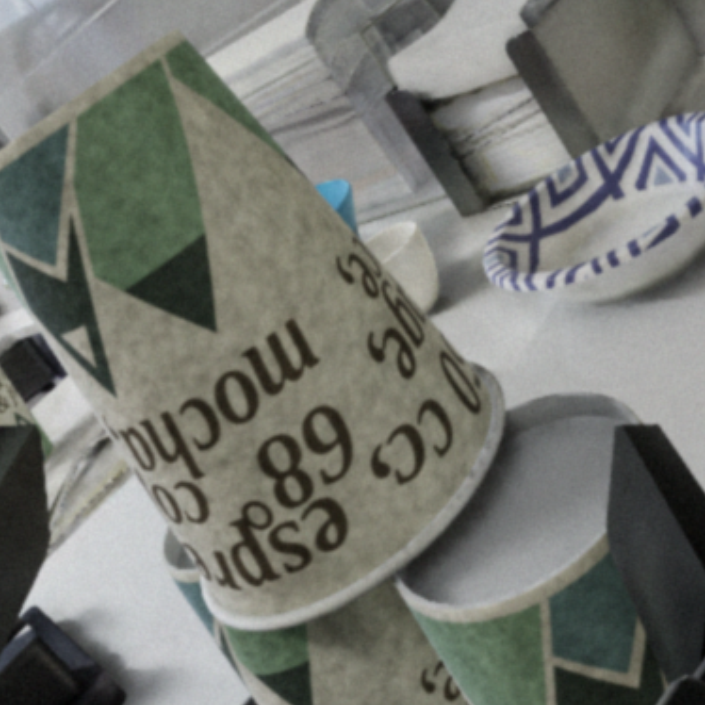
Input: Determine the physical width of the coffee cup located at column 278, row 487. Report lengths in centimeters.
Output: roughly 6.9 centimeters
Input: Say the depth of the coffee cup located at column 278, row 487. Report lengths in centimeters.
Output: roughly 19.3 centimeters
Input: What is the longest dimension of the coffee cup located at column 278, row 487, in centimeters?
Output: roughly 11.5 centimeters
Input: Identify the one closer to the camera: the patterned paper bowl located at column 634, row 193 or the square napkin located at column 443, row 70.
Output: the patterned paper bowl
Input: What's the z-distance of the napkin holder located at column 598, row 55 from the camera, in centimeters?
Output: roughly 62.6 centimeters
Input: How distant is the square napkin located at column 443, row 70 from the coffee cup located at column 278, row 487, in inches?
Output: roughly 19.7 inches
